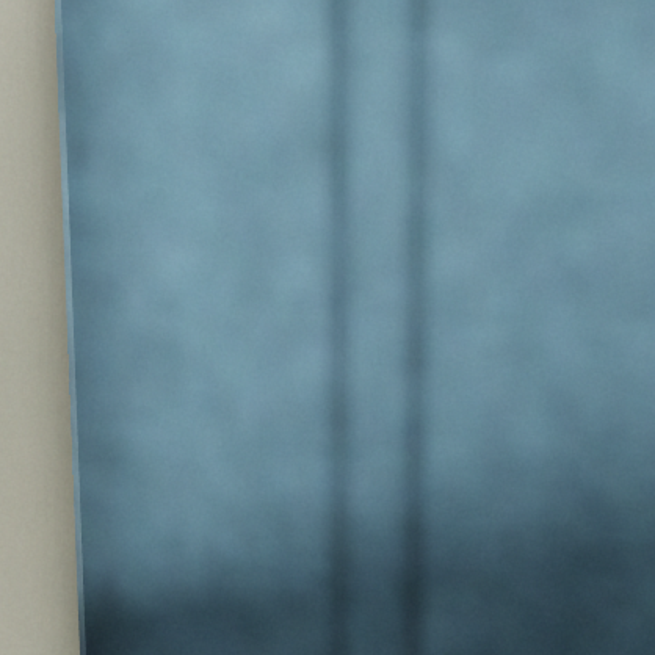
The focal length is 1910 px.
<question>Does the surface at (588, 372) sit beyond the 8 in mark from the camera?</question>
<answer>no</answer>
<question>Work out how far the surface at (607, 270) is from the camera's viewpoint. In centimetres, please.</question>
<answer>~8.9 cm</answer>
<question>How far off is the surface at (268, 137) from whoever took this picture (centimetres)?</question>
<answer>~9.1 cm</answer>
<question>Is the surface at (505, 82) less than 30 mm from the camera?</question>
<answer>no</answer>
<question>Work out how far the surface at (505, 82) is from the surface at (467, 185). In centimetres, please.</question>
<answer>~0.5 cm</answer>
